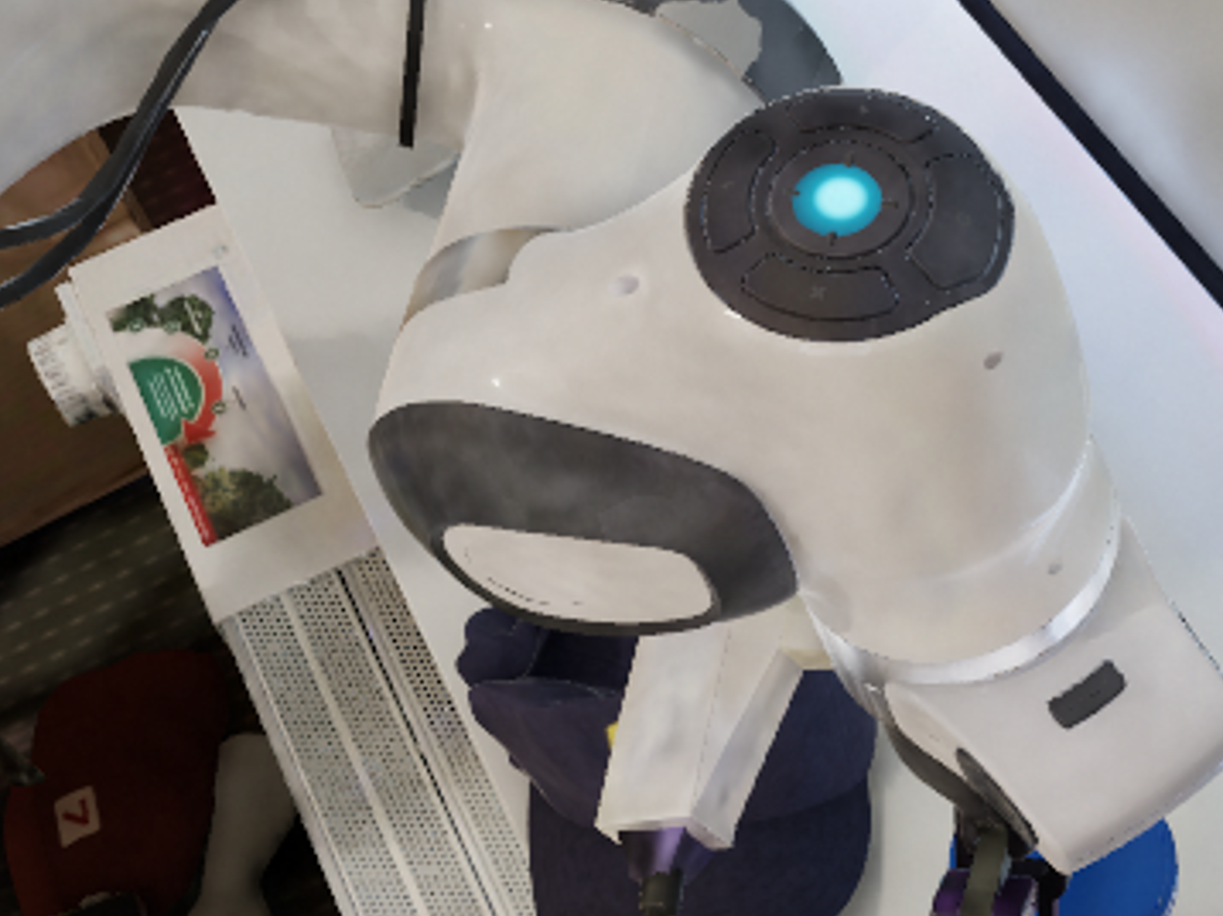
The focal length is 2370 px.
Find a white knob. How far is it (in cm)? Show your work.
Pixel: (66, 353)
Edge pixels: (46, 335), (94, 419)
Apparent size = sqrt((94 - 46)^2 + (419 - 335)^2) = 97 px
Actual size: about 6.0 cm
Distance = focal length * actual size / apparent size = 2370 * 6.0 / 97 = 146.6 cm
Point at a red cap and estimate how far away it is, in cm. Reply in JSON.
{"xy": [148, 818], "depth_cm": 196.9}
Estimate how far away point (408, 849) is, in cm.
129.0
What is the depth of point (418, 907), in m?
1.27
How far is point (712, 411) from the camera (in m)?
0.54
